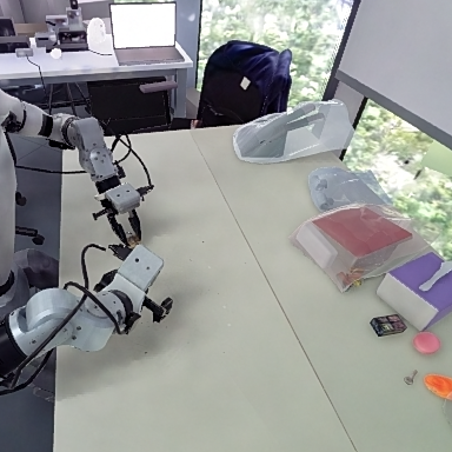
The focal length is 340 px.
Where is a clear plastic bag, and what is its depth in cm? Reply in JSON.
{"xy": [304, 123], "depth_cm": 96.5}
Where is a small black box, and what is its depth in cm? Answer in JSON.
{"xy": [386, 325], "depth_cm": 59.9}
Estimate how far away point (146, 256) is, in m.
0.488
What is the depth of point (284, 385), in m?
0.537
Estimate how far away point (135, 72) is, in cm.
173.0
